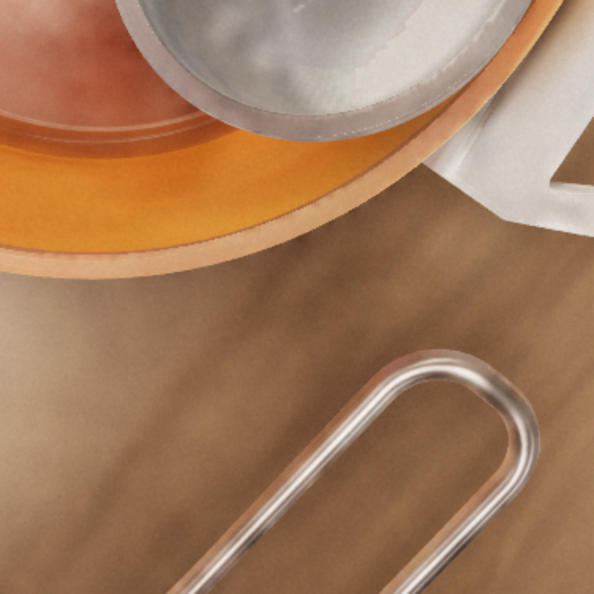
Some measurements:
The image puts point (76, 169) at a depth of 12.0 centimetres.
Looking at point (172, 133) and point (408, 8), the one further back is point (172, 133).
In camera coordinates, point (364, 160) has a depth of 9.9 centimetres.
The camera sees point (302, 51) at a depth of 10.5 centimetres.
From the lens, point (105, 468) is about 14.3 centimetres away.
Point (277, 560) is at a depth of 15.0 centimetres.
